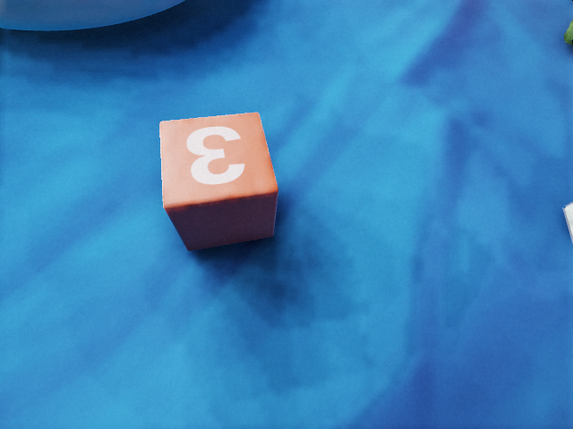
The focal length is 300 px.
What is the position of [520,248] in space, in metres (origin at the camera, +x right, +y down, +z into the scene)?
(0.087, 0.013, 0.111)

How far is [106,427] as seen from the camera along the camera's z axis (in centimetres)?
7.6

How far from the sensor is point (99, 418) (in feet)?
0.251

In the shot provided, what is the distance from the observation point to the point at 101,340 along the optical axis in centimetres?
8.5

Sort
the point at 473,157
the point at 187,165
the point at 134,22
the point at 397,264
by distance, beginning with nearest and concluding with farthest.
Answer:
the point at 187,165 < the point at 397,264 < the point at 473,157 < the point at 134,22

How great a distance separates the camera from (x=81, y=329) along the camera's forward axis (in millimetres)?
86

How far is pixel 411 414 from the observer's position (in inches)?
3.22

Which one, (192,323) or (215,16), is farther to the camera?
(215,16)

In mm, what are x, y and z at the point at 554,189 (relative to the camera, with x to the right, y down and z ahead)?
(114, -11, 127)

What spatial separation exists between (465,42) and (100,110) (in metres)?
0.200

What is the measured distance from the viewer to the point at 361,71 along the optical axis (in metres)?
0.155

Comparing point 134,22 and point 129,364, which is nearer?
point 129,364

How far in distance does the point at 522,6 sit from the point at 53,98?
28.8 centimetres

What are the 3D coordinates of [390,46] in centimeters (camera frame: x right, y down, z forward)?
(5.8, -9.4, 16.7)

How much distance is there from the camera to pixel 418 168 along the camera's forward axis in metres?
0.125

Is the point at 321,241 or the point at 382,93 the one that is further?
the point at 382,93

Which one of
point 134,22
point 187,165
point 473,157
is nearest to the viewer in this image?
point 187,165

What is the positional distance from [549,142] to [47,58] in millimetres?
239

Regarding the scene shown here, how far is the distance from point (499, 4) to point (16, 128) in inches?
11.38

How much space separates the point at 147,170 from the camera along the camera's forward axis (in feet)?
0.376

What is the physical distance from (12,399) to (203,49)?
15.6cm

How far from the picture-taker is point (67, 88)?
132 mm

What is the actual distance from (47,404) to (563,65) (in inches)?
10.92
